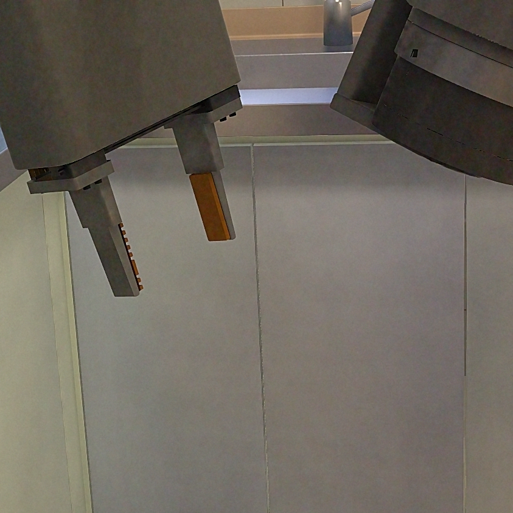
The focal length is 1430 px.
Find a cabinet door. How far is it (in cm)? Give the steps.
Location: (375, 371)
Edge pixels: (261, 336), (464, 336)
Apparent size = 464 - 261 = 203 px
Actual size: about 29.1 cm
Distance = focal length * actual size / apparent size = 1430 * 29.1 / 203 = 205.0 cm
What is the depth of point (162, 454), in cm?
218.8
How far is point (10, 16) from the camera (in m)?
0.659
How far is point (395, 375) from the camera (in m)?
2.080
